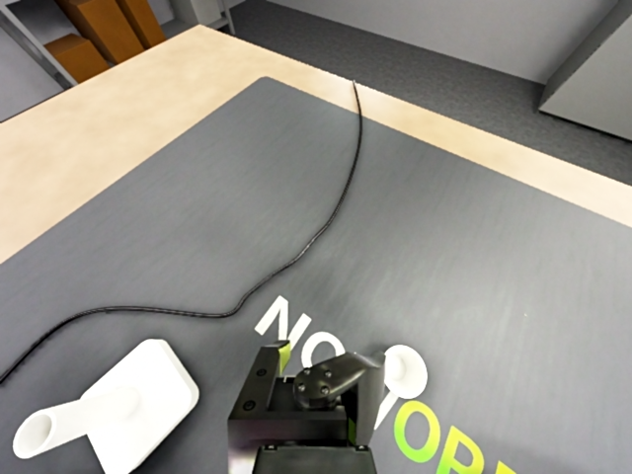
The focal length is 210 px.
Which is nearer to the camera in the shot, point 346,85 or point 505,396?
point 505,396

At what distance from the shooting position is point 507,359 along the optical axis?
197 mm

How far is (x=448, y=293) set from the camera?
0.734ft

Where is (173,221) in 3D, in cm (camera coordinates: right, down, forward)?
(-17.9, -1.9, 26.1)

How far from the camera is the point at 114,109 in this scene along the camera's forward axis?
360 millimetres

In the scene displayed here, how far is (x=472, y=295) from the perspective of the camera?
223 mm

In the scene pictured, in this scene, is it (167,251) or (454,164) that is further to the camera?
(454,164)

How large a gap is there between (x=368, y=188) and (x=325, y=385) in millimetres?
252

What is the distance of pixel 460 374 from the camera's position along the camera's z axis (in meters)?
0.192

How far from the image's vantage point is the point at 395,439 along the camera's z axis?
0.565 feet

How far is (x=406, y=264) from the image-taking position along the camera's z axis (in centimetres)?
23.8

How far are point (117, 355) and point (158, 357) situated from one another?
52 millimetres

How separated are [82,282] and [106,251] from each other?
0.038 metres

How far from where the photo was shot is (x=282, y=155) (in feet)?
1.019

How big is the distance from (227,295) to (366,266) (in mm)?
156

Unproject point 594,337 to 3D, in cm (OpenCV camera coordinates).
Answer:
(27.6, 9.9, 20.6)

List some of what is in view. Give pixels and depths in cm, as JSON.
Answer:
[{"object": "white cylinder", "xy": [40, 426], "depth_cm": 12.2}, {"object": "black cable", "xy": [253, 290], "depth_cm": 22.0}]

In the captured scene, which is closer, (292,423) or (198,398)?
(292,423)
